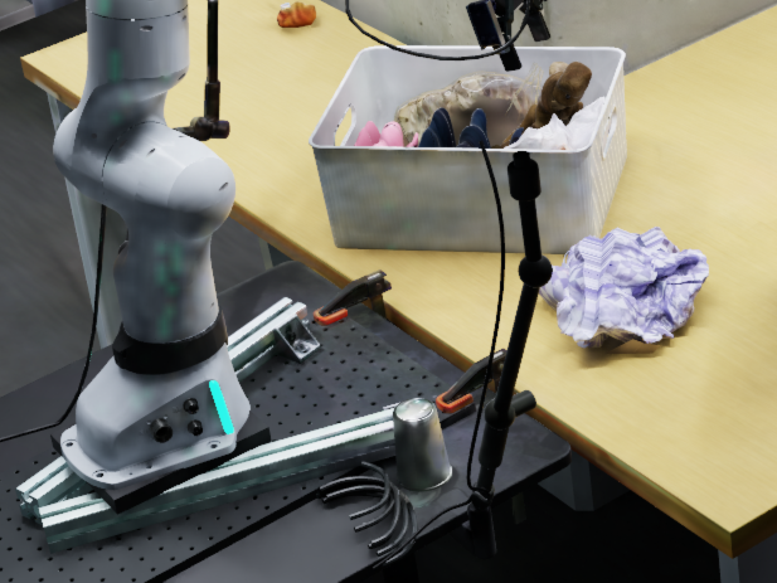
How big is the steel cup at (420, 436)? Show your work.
Real size ≈ 10.6 cm
Endpoints: (418, 397), (425, 490)
Size in the image = √((425 − 418)² + (490 − 397)²) = 93 px
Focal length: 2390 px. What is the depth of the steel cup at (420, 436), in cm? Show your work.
Depth = focal length × real size / size in the image = 2390 × 10.6 / 93 = 272.4 cm
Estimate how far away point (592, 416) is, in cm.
281.6
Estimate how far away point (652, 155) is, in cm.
334.1
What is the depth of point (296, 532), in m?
2.69
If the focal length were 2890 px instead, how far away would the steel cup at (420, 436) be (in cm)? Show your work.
Depth = focal length × real size / size in the image = 2890 × 10.6 / 93 = 329.4 cm
